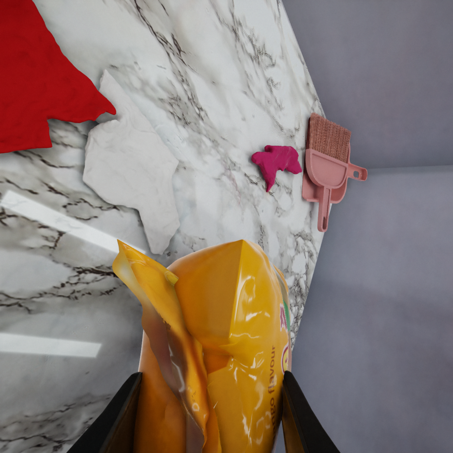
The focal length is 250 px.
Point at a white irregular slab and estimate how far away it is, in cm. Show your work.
Position in the image: (143, 185)
Endpoints: (95, 192), (161, 138)
Span in pixels = √((161 - 95)² + (192 - 138)²) = 85 px
Actual span ≈ 6.8 cm
Distance = focal length · actual span / span in pixels = 250 · 6.8 / 85 = 20.0 cm
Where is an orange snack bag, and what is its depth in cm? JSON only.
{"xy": [201, 373], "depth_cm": 9.8}
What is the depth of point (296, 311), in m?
0.451
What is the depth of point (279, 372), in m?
0.114
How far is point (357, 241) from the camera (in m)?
0.527
